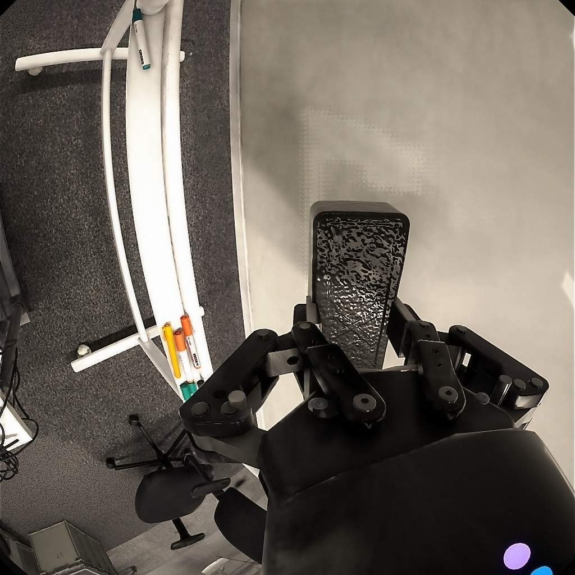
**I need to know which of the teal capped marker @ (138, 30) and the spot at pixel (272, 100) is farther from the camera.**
Between the spot at pixel (272, 100) and the teal capped marker @ (138, 30), the one that lies farther from the camera is the teal capped marker @ (138, 30).

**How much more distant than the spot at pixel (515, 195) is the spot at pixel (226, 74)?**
The difference in camera distance, the spot at pixel (226, 74) minus the spot at pixel (515, 195), is 39.2 in.

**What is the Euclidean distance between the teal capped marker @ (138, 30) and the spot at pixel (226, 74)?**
Going straight from the teal capped marker @ (138, 30) to the spot at pixel (226, 74) covers 44.0 in.

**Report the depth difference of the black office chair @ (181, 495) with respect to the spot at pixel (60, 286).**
Behind the spot at pixel (60, 286), at a greater camera distance, sits the black office chair @ (181, 495), by 8.5 in.

